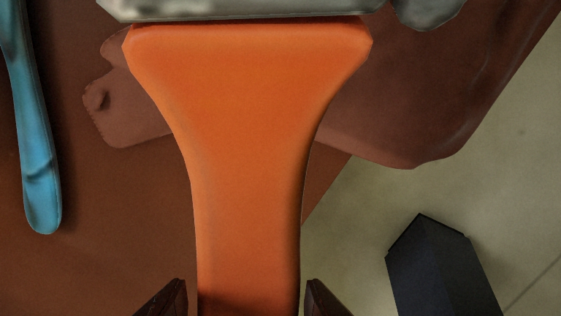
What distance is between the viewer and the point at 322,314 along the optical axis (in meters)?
0.116

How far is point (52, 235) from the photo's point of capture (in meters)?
0.258

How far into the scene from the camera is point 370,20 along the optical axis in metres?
0.203

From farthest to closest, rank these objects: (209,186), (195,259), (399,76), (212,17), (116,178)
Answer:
1. (195,259)
2. (116,178)
3. (399,76)
4. (209,186)
5. (212,17)

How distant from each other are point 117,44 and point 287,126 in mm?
120

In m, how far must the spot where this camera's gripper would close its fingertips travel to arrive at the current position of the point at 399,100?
0.106

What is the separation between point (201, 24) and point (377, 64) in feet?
0.402

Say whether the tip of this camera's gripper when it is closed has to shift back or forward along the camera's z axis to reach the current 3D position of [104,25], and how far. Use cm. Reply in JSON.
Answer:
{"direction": "forward", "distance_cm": 6.8}

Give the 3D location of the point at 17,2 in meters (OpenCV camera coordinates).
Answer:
(-0.086, -0.051, 0.196)

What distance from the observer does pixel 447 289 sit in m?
0.422

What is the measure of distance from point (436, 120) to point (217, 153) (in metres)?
0.121

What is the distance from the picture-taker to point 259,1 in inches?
3.87

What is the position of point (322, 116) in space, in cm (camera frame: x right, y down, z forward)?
(0.8, -0.8, 11.3)

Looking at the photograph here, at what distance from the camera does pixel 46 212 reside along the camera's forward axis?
0.787ft

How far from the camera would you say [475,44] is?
0.651 ft

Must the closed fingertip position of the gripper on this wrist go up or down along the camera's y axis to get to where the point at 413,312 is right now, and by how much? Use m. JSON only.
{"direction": "down", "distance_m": 0.087}

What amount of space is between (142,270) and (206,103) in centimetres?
17.7

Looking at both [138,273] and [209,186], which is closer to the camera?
[209,186]

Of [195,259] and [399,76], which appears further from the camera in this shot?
[195,259]

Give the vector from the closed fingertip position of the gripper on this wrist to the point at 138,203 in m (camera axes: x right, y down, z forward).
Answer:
(-0.051, -0.008, 0.108)

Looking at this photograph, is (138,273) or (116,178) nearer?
(116,178)

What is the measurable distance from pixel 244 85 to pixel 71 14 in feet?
0.410

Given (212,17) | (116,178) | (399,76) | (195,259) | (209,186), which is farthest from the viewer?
(195,259)

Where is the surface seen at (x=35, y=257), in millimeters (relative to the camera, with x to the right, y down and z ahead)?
(-109, 44, 265)

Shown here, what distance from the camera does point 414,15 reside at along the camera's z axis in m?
0.108

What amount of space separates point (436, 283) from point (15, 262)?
0.289 metres

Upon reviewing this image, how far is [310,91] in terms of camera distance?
109mm
